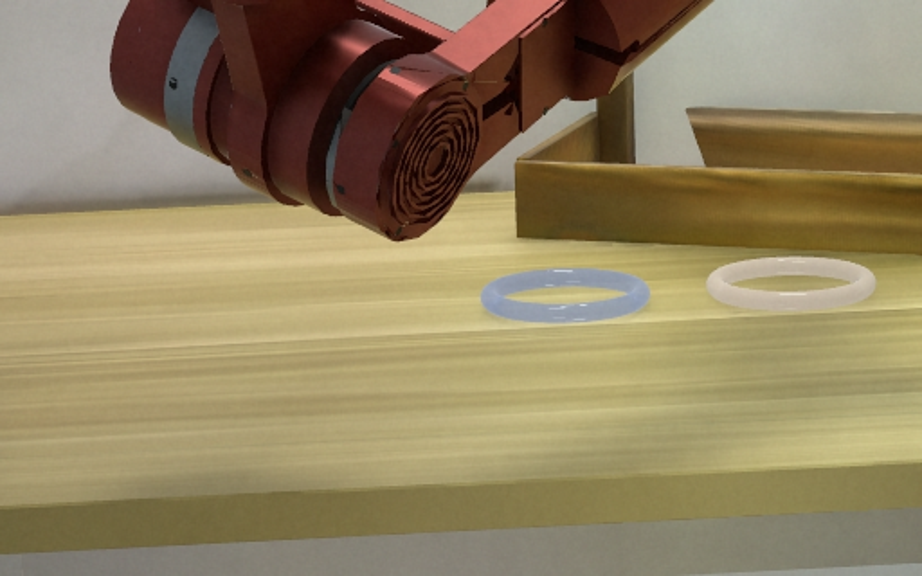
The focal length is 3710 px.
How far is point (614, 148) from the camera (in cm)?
181.1
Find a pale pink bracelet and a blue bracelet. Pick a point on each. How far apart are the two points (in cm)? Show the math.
Pale pink bracelet: at (750, 269), depth ≈ 161.7 cm
Blue bracelet: at (519, 312), depth ≈ 155.6 cm
Gap in the image plane ≈ 10.3 cm
Depth gap = 161.7 − 155.6 = 6.1 cm
Total distance = √(gap in the image plane² + depth gap²) = √(10.3² + 6.1²) = 12.0 cm
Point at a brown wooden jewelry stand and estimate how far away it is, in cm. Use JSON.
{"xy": [757, 200], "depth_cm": 167.3}
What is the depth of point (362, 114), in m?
1.248
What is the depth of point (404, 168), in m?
1.251
